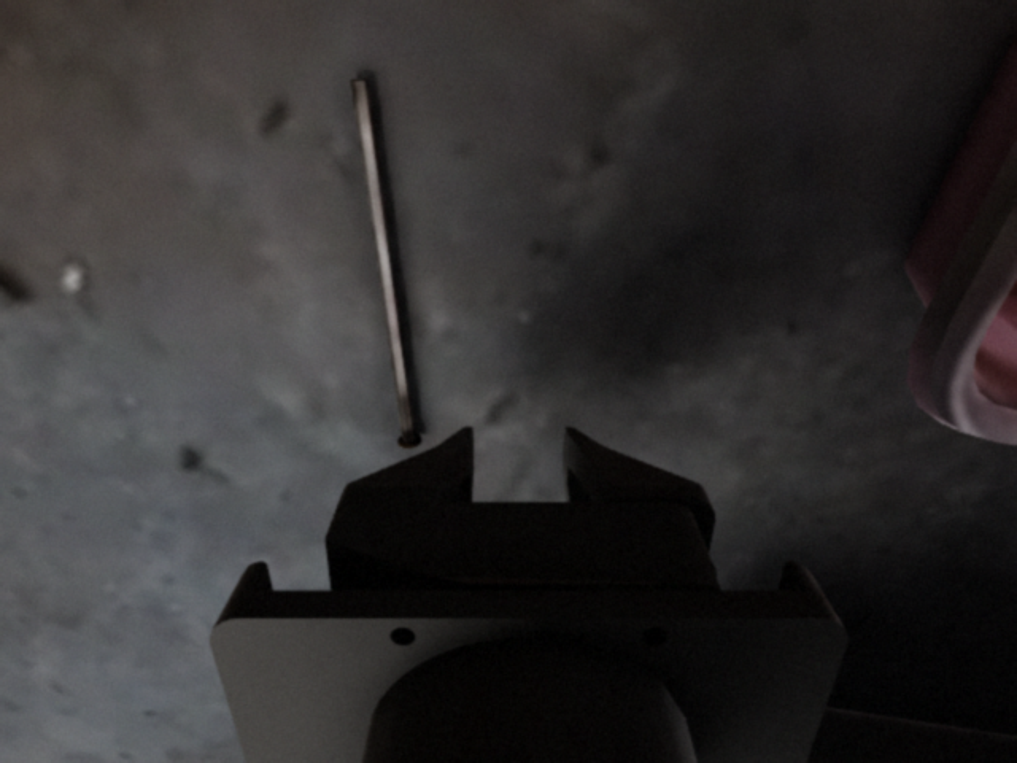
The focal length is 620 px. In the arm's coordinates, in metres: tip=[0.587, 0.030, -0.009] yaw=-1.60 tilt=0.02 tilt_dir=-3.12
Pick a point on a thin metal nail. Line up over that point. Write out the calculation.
Thin metal nail: at (404, 412)
Where the gripper would land: (517, 407)
Offset right in the picture ≈ -0.040 m
Offset up in the picture ≈ 0.002 m
Picture right, in the arm's axes = (cos(yaw), sin(yaw)) = (cos(-1.60), sin(-1.60)) = (-0.029, -1.000)
Picture up, in the arm's axes = (-sin(yaw), cos(yaw)) = (1.000, -0.029)
Move = offset right × picture right + offset up × picture up = -0.040 × (-0.029, -1.000) + 0.002 × (1.000, -0.029) = (0.003, 0.040) m
Goal = tip + move = (0.587, 0.030) + (0.003, 0.040) = (0.590, 0.070) m
Distance to move = √(0.003² + 0.040²) = 0.040 m
Already lined up (within 0.02 m)? 0.040 ≥ 0.02, so no
